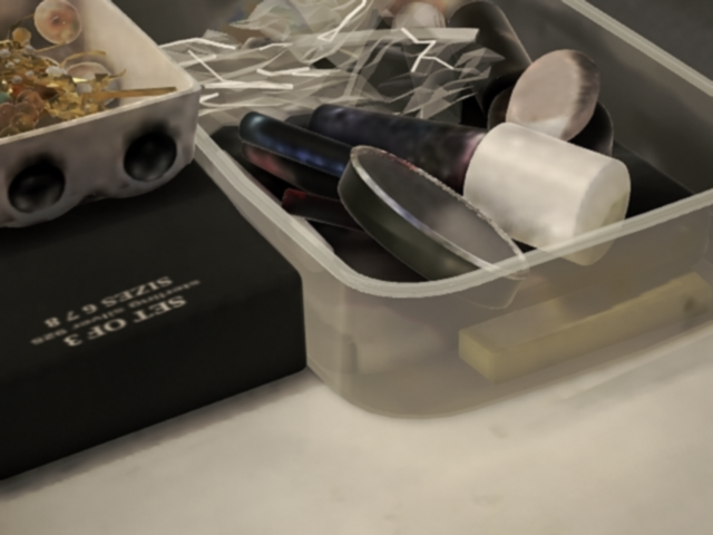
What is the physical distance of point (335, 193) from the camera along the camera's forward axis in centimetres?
58.0

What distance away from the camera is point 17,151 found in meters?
0.526

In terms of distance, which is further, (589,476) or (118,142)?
(118,142)

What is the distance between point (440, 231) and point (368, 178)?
0.080 ft

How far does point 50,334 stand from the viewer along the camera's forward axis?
1.656 feet

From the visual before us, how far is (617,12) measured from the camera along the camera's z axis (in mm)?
634

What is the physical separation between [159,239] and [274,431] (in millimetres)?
66

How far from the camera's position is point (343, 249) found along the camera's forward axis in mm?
572

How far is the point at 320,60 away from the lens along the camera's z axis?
26.33 inches

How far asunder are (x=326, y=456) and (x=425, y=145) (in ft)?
0.356

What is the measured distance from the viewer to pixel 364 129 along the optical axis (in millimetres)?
585

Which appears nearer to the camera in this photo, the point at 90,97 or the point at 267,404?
the point at 267,404

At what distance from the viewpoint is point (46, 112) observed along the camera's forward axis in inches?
22.49

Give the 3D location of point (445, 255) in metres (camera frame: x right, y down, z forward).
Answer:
(0.024, -0.003, 0.508)

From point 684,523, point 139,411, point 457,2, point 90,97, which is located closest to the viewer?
point 684,523

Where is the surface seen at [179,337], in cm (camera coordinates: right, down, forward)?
(-4.8, 1.9, 51.3)

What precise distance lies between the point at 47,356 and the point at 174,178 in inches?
3.54
